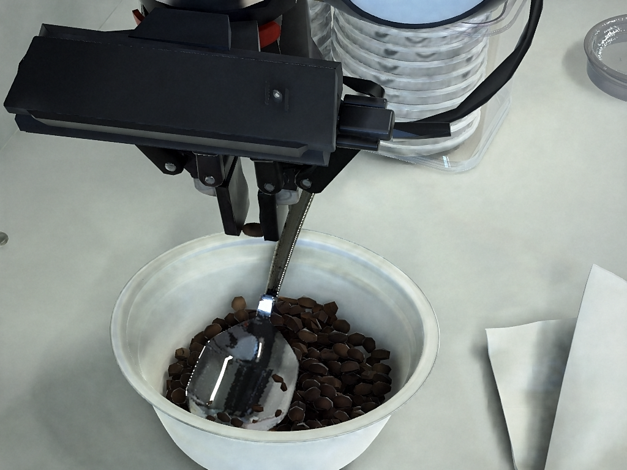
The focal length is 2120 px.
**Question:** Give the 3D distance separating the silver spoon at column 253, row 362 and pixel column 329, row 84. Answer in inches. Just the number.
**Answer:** 9.6

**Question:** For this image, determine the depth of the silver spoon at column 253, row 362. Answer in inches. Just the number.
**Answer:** 40.6

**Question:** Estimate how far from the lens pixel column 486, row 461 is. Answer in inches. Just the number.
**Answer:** 40.1

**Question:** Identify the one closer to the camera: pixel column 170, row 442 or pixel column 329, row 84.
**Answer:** pixel column 329, row 84

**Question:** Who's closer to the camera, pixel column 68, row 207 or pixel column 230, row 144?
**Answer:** pixel column 230, row 144

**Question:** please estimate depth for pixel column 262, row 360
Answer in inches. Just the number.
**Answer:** 40.6

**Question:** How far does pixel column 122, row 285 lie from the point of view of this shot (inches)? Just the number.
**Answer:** 43.8

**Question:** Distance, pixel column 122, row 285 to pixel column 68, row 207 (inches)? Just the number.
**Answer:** 2.9

